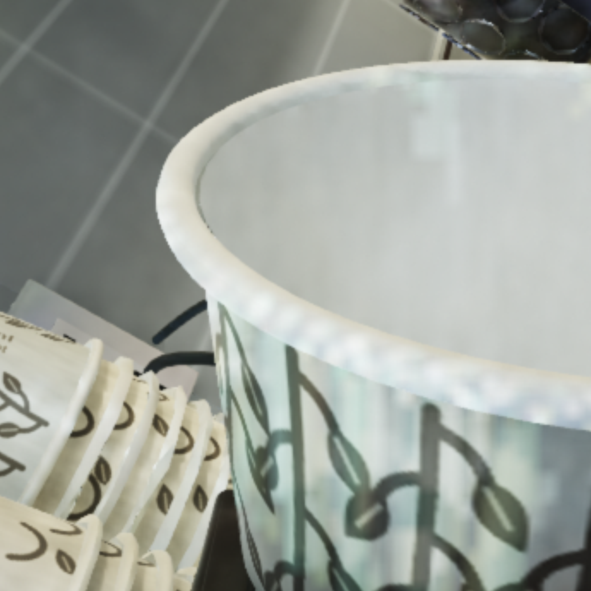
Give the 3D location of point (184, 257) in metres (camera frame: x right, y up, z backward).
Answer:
(-0.010, 0.003, -0.102)

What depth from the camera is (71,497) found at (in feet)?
1.016

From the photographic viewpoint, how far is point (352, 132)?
151 mm

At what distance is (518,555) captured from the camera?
0.095 meters

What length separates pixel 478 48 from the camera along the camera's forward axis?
102.3 cm

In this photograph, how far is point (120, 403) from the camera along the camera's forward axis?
1.073 feet

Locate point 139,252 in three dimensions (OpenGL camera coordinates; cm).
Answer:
(-10.4, 2.9, -75.1)

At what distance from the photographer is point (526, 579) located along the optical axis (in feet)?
0.315

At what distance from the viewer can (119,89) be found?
0.843 m

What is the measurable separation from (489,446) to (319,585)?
3.0 centimetres

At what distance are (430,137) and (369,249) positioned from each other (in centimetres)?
1.8

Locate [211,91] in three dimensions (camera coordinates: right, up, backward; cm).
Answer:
(-6.8, 16.5, -90.2)

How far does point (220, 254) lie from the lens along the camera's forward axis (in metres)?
0.099

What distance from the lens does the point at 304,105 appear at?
0.473 feet
